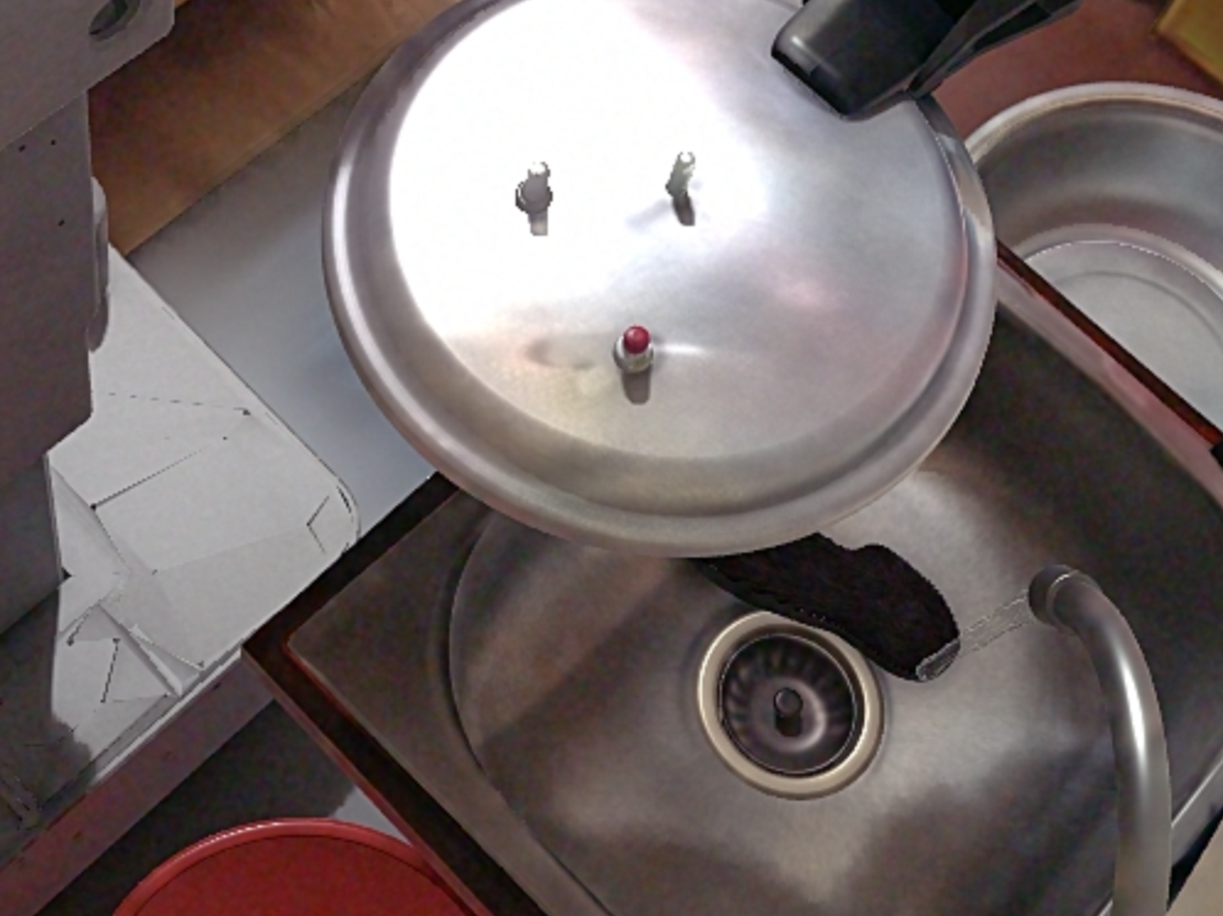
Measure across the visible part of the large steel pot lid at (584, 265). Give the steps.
True size ≈ 25.0 cm
Edge pixels: (326, 299), (989, 213)
Size in the image = √((989 − 326)² + (299 − 213)²) = 669 px
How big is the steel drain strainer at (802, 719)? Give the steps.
True size ≈ 7.5 cm
Edge pixels: (736, 653), (839, 756)
Size in the image = √((839 − 736)² + (756 − 653)²) = 146 px
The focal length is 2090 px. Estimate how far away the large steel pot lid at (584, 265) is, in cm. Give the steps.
Distance from the camera = focal length × true size / size in the image = 2090 × 25.0 / 669 = 78.1 cm
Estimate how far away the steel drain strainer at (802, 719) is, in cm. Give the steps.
Distance from the camera = focal length × true size / size in the image = 2090 × 7.5 / 146 = 107.4 cm
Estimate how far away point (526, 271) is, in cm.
73.9
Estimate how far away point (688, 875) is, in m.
1.060
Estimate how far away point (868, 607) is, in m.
1.128
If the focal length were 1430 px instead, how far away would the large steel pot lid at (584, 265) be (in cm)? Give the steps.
Distance from the camera = focal length × true size / size in the image = 1430 × 25.0 / 669 = 53.4 cm
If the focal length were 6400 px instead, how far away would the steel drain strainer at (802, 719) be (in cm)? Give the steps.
Distance from the camera = focal length × true size / size in the image = 6400 × 7.5 / 146 = 328.8 cm
